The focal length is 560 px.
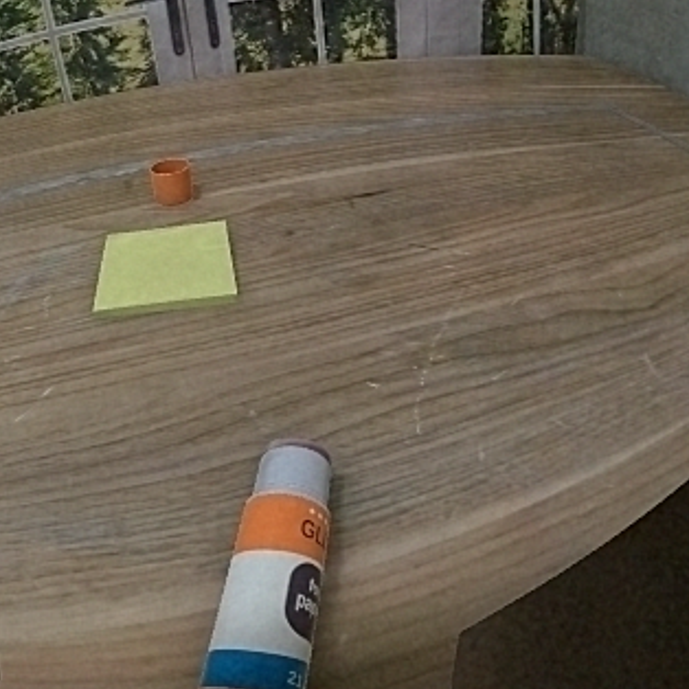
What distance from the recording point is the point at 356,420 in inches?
8.86

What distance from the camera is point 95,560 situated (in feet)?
0.553

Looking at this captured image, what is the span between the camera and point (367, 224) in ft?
1.129

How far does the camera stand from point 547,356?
25.6 cm

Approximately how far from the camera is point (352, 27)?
0.668 m

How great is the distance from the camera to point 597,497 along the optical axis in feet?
0.647

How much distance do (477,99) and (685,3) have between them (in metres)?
0.415

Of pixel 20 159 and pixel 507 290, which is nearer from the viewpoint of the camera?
pixel 507 290

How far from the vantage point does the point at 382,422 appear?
8.85 inches

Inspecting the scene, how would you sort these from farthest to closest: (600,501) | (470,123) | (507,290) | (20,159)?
1. (470,123)
2. (20,159)
3. (507,290)
4. (600,501)

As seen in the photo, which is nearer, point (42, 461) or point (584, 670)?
point (584, 670)

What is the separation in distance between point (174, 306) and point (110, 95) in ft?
1.511

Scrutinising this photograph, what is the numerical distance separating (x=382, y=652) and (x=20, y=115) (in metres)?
0.665

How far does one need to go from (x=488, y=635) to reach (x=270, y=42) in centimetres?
71.5

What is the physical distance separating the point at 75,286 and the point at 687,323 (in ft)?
1.129

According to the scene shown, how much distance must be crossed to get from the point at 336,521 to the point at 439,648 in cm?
5.8

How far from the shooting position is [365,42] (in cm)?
68.8

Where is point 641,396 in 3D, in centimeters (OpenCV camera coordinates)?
(13.8, 2.6, 23.7)

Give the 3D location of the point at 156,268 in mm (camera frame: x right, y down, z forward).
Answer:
(-102, -41, 292)

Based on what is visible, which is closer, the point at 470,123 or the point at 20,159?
the point at 20,159

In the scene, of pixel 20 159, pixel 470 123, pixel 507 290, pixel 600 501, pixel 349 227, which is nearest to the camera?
pixel 600 501

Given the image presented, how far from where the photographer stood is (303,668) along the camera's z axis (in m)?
0.132

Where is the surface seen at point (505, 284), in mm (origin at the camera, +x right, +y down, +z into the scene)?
(89, -31, 300)
